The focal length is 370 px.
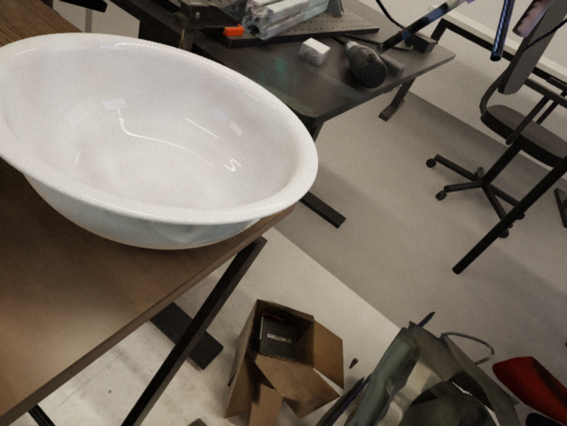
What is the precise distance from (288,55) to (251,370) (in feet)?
2.06

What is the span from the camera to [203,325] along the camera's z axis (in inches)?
13.34

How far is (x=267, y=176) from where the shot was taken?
299mm

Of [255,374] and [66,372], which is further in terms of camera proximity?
[255,374]

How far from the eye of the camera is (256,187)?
30.1cm

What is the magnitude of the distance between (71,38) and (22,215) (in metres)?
0.13

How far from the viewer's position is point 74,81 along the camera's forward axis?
275mm

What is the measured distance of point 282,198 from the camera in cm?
21.5

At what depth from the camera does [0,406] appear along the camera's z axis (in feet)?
0.52

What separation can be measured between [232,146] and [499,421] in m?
0.66

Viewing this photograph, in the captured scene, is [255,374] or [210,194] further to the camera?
[255,374]

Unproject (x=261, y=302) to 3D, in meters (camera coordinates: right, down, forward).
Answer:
(-0.052, 0.211, 0.884)

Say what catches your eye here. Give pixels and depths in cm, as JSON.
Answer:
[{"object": "white charger", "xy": [308, 51], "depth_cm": 55.2}, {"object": "white bowl", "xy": [136, 131], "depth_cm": 31.6}]

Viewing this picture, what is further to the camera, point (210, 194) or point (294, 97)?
point (294, 97)

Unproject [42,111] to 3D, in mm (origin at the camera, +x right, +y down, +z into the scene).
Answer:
(-163, -69, 253)

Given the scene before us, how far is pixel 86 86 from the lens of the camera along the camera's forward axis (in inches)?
11.19

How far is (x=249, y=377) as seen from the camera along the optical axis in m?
0.81

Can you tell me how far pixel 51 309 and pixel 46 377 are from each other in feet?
0.12
